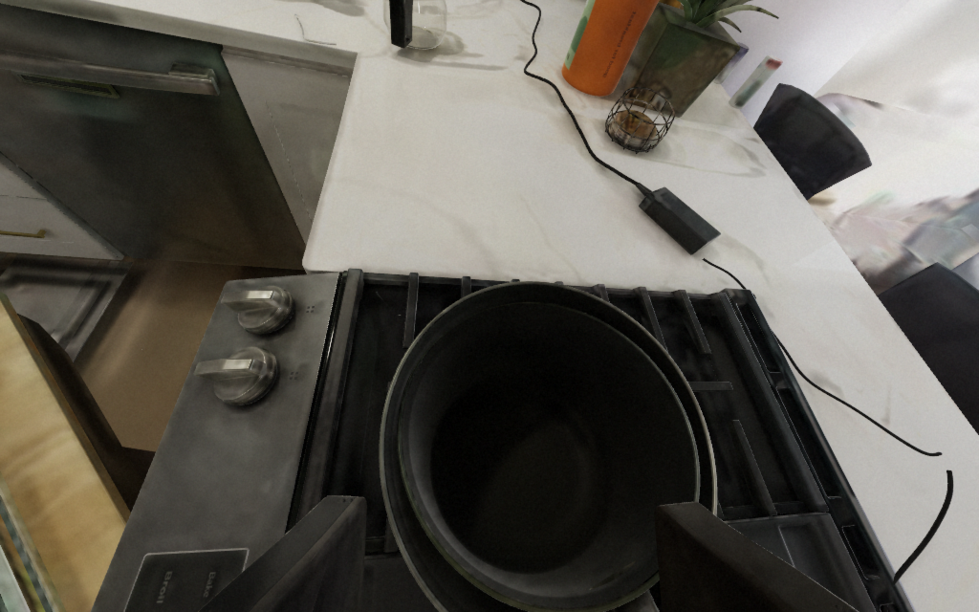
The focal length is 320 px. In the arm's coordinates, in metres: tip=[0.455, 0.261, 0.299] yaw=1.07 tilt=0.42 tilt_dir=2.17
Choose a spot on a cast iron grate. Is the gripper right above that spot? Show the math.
Cast iron grate: at (766, 405)
Going straight down, the gripper lands at: (439, 502)
Gap right in the image ~ 0.372 m
Gap up in the image ~ 0.092 m
Image right, in the arm's axes = (cos(yaw), sin(yaw)) = (cos(1.07), sin(1.07)) = (0.480, 0.877)
Image up, in the arm's axes = (-sin(yaw), cos(yaw)) = (-0.877, 0.480)
Move = gap right * image right + gap up * image up = 0.372 * (0.480, 0.877) + 0.092 * (-0.877, 0.480) = (0.098, 0.370) m
Goal = tip + move = (0.455, 0.261) + (0.098, 0.370) = (0.553, 0.631) m
Distance to move = sqrt(0.098**2 + 0.370**2) = 0.383 m
Lined up (within 0.02 m)? 0.383 >= 0.02, so no
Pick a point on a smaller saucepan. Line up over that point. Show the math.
Smaller saucepan: at (514, 457)
Going straight down, the gripper lands at: (439, 502)
Gap right in the image ~ 0.062 m
Gap up in the image ~ 0.032 m
Image right, in the arm's axes = (cos(yaw), sin(yaw)) = (cos(1.07), sin(1.07)) = (0.480, 0.877)
Image up, in the arm's axes = (-sin(yaw), cos(yaw)) = (-0.877, 0.480)
Move = gap right * image right + gap up * image up = 0.062 * (0.480, 0.877) + 0.032 * (-0.877, 0.480) = (0.002, 0.070) m
Goal = tip + move = (0.455, 0.261) + (0.002, 0.070) = (0.457, 0.331) m
Distance to move = sqrt(0.002**2 + 0.070**2) = 0.070 m
Already lined up (within 0.02 m)? 0.070 >= 0.02, so no
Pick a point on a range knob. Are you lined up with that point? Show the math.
Range knob: at (268, 299)
Going straight down, the gripper lands at: (439, 502)
Gap right in the image ~ -0.175 m
Gap up in the image ~ 0.165 m
Image right, in the arm's axes = (cos(yaw), sin(yaw)) = (cos(1.07), sin(1.07)) = (0.480, 0.877)
Image up, in the arm's axes = (-sin(yaw), cos(yaw)) = (-0.877, 0.480)
Move = gap right * image right + gap up * image up = -0.175 * (0.480, 0.877) + 0.165 * (-0.877, 0.480) = (-0.229, -0.074) m
Goal = tip + move = (0.455, 0.261) + (-0.229, -0.074) = (0.226, 0.187) m
Distance to move = sqrt((-0.229)**2 + (-0.074)**2) = 0.241 m
Lined up (within 0.02 m)? 0.241 >= 0.02, so no
